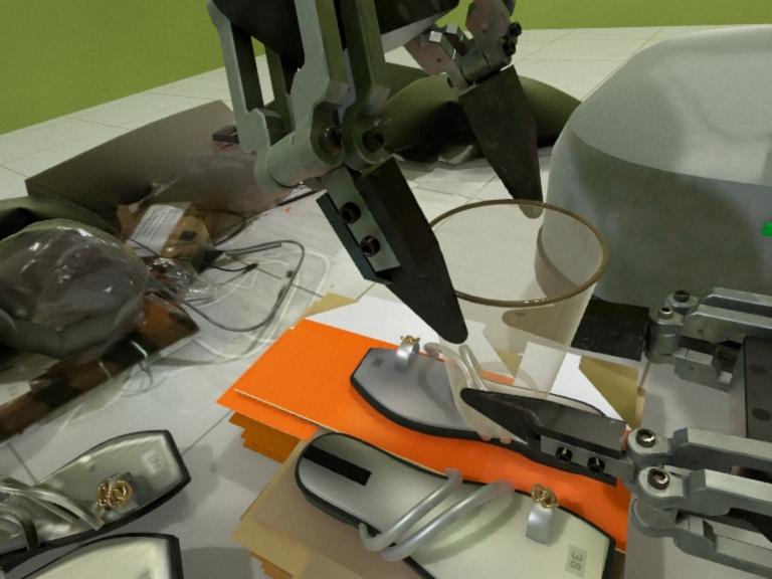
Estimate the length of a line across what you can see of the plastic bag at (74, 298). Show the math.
Actual size ≈ 19.0 cm
Edge pixels: (74, 221), (74, 353)
Size in pixels = 353 - 221 = 132 px
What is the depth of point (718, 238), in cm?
35.5
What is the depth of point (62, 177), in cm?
103.1
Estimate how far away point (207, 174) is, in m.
0.96
